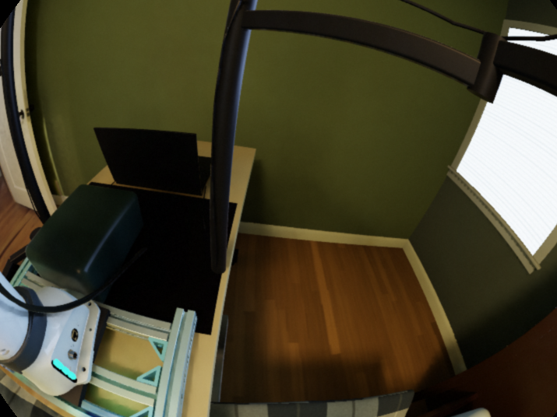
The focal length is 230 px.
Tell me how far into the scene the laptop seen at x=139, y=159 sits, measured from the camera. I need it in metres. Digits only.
0.604
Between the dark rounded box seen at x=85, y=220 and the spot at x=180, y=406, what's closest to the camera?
spot at x=180, y=406
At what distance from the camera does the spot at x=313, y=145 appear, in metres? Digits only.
1.275
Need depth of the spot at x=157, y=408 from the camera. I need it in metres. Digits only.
0.233
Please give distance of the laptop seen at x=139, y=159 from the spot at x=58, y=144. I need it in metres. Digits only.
1.341
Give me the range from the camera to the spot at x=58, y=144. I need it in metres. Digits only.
1.116
